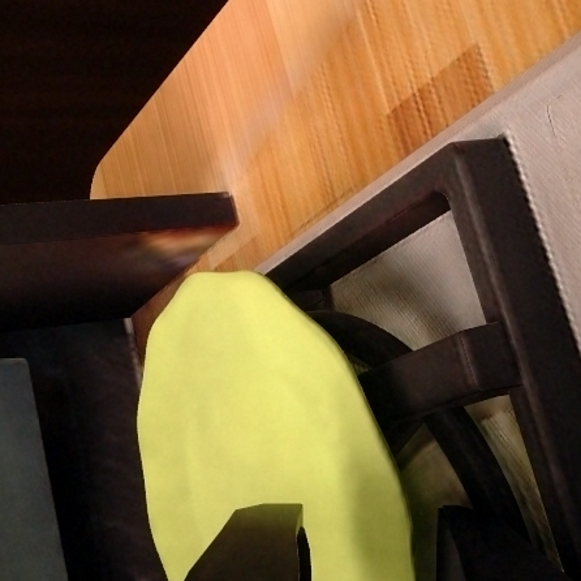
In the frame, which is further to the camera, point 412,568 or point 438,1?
point 438,1

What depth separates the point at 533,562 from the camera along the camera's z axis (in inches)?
5.18

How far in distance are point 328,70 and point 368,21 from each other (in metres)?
0.017

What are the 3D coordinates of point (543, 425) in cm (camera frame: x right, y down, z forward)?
(3.8, 2.0, 14.7)

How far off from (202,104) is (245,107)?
0.93 inches

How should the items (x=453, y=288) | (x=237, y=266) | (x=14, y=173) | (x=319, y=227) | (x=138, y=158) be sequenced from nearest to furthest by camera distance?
(x=453, y=288) < (x=319, y=227) < (x=237, y=266) < (x=138, y=158) < (x=14, y=173)

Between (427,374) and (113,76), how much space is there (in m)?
0.412

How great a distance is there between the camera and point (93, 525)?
0.298m

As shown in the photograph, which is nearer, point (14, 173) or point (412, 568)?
point (412, 568)

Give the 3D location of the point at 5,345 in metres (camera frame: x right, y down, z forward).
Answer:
(-0.088, 0.017, 0.302)

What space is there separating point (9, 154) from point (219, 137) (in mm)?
248

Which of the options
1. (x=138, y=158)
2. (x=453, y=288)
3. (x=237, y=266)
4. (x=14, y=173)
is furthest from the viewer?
(x=14, y=173)

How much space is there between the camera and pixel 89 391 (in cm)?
31.0

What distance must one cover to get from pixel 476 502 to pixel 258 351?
0.170 ft

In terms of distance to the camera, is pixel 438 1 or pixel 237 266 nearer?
pixel 438 1

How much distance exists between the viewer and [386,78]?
0.671ft

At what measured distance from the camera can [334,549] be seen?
0.173 m

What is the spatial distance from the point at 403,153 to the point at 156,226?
3.00 inches

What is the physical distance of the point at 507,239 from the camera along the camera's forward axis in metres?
0.155

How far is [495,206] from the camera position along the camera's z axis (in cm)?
15.6

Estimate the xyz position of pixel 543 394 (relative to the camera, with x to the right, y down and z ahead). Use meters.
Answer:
(0.039, 0.016, 0.148)

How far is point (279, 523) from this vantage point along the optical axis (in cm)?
14.3

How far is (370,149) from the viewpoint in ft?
0.693
